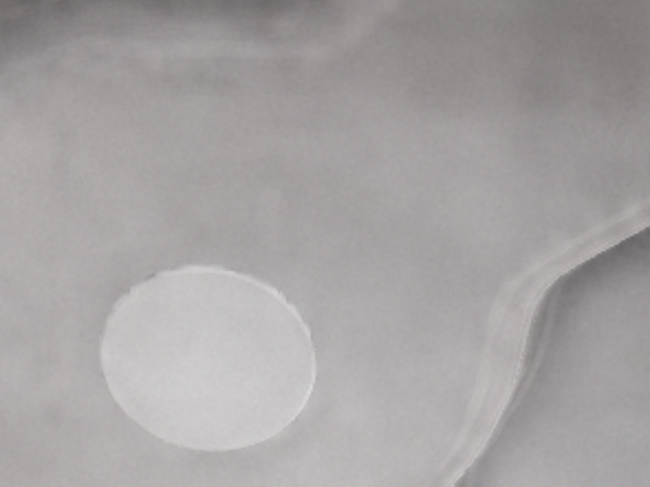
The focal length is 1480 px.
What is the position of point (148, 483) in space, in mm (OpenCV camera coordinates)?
(-21, 28, 177)

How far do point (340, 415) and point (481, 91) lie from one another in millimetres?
43

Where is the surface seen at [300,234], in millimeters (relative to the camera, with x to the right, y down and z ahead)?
(-3, -1, 160)

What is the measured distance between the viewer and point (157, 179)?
158 millimetres

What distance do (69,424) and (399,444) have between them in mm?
38

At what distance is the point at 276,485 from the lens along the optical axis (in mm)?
176

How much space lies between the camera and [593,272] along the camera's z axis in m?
0.177

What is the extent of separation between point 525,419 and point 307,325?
3.8cm

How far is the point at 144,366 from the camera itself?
167 mm

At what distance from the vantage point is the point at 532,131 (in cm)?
15.3

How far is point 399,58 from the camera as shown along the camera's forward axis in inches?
5.91

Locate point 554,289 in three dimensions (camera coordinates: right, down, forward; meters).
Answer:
(0.028, 0.006, 0.178)

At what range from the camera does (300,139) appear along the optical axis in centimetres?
15.5

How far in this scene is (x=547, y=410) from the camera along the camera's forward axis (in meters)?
0.187

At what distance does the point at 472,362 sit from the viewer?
0.167 m

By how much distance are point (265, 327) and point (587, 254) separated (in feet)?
0.119

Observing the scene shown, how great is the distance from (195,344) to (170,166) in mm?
21
